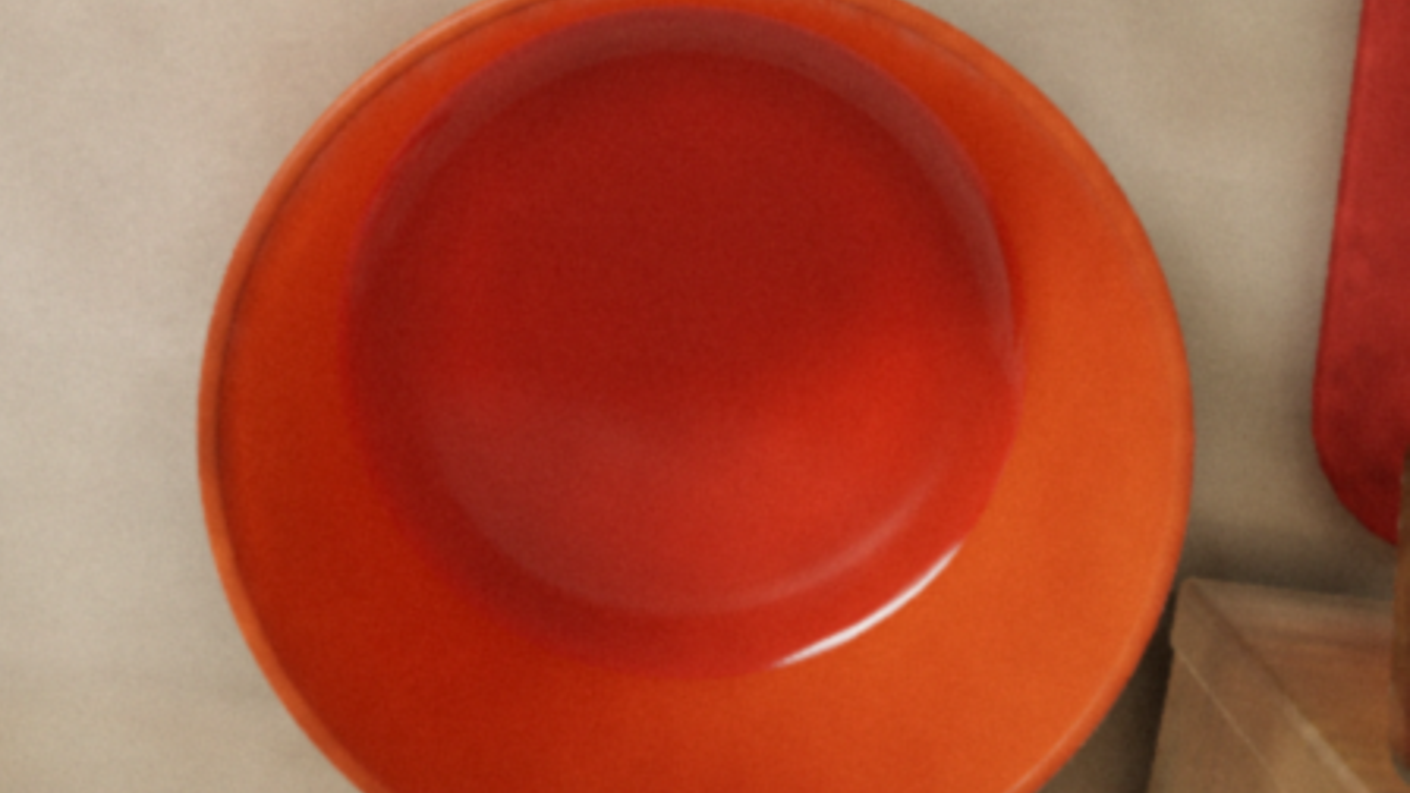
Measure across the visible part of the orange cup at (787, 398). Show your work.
True span ≈ 7.4 cm
Endpoints: (199, 398), (1192, 398)
Apparent span = 1192 - 199 = 993 px
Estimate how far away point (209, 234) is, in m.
0.191
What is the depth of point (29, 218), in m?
0.191
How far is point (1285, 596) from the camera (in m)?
0.192
